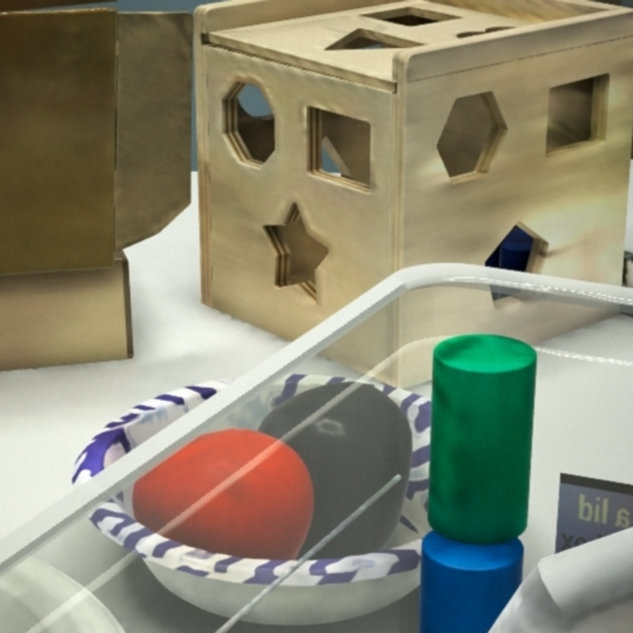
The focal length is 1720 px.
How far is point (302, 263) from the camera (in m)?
0.852
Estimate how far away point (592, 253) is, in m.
0.783
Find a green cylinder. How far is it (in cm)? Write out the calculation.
Pixel: (470, 500)
Endpoints: (478, 544), (485, 334)
Size in pixels = sqrt((485 - 478)^2 + (544 - 334)^2) = 210 px
Physical size ≈ 5.9 cm
Distance from the camera = focal length * physical size / size in pixels = 1720 * 5.9 / 210 = 48.3 cm
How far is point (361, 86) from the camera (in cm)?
70.0
